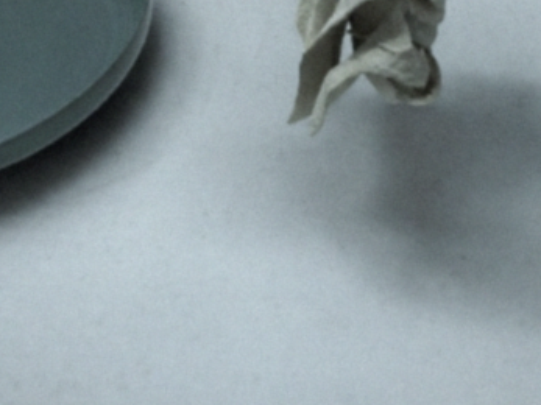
Question: Could you check which is nearer to the camera, the grey-green plate seen at (3, 2) or the beige cloth seen at (388, 2)?
Answer: beige cloth

Question: Who's closer to the camera, the point at (374, 21) or the point at (156, 27)?
Answer: point at (374, 21)

Question: From the camera, how far is the point at (295, 172)? Answer in cm. Just the number.
Answer: 46.3

Question: The beige cloth seen at (388, 2) and the grey-green plate seen at (3, 2): distance? Answer in cm. Just the number.
Answer: 33.1

Question: closest to cam between the point at (429, 326) and the point at (493, 98)?
Answer: point at (429, 326)

Question: Need depth of the point at (479, 234) from the camera. Answer in cm. Just the number.
Answer: 41.7

Question: What depth does the camera see the point at (540, 312) at? Answer in cm. Just the number.
Answer: 38.5

